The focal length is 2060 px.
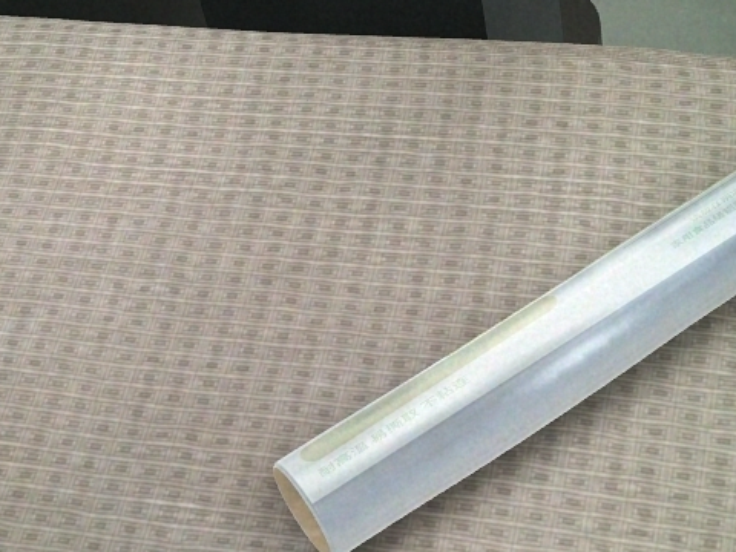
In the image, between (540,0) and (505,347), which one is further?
(540,0)

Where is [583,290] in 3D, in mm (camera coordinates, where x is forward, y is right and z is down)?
(703, 73, 5)

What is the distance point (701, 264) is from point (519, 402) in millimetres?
82

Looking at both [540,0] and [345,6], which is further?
[540,0]

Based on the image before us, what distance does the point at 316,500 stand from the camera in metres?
0.669

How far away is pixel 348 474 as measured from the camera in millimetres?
673

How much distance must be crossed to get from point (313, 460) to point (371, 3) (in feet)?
1.128

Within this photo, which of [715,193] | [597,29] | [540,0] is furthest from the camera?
[597,29]

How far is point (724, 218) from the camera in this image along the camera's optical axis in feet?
2.341

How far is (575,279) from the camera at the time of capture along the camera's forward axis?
2.326 ft

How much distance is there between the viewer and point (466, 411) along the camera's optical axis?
0.683 m

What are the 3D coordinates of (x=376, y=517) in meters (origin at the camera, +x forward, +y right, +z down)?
(0.678, 0.003, 0.079)

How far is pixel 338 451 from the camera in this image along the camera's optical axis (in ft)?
2.222

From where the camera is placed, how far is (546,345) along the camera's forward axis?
692 mm

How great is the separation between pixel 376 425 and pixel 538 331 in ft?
0.210

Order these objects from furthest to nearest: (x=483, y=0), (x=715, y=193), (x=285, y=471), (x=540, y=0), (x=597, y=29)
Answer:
1. (x=597, y=29)
2. (x=540, y=0)
3. (x=483, y=0)
4. (x=715, y=193)
5. (x=285, y=471)

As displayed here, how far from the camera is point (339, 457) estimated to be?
2.217 ft

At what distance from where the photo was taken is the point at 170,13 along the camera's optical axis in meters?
1.691

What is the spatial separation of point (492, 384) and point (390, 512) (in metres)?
0.055

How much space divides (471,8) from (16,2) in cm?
85.6

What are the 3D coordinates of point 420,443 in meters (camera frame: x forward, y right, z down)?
(0.679, 0.017, 0.055)

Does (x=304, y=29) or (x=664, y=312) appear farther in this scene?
(x=304, y=29)
